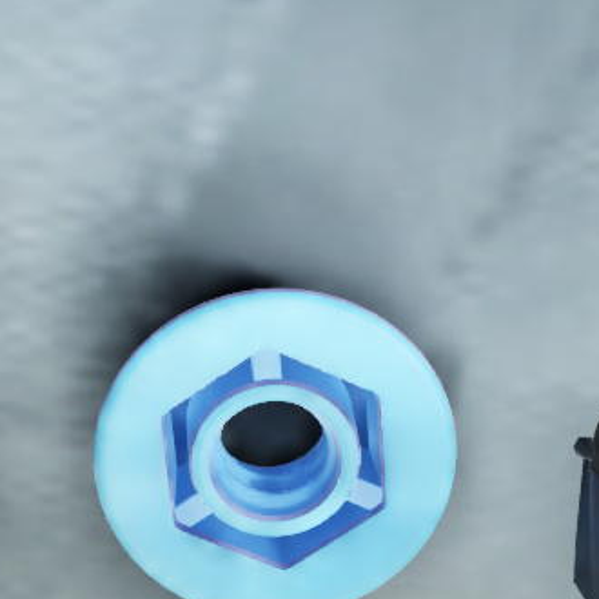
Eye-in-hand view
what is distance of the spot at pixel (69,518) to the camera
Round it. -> 6 in
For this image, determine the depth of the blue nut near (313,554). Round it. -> 5 in
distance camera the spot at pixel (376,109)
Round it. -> 5 in
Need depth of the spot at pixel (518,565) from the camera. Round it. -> 6 in
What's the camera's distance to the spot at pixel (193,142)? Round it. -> 5 in
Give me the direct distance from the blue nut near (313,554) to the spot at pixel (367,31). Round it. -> 2 in
